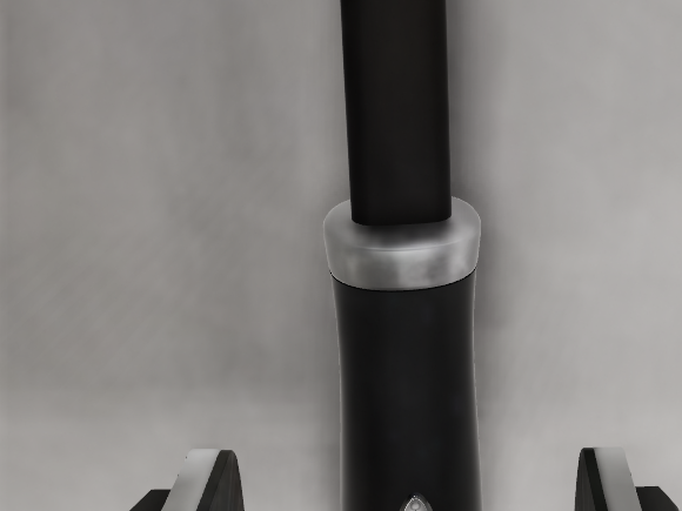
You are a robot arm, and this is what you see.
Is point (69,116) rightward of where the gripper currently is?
no
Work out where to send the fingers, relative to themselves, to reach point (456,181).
0.8cm to the right, 3.8cm up and 3.4cm forward, relative to the hand.
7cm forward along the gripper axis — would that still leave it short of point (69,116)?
no
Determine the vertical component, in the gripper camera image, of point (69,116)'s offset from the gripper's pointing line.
About 5.0cm up.
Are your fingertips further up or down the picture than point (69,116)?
In the picture, the fingertips appear further down.
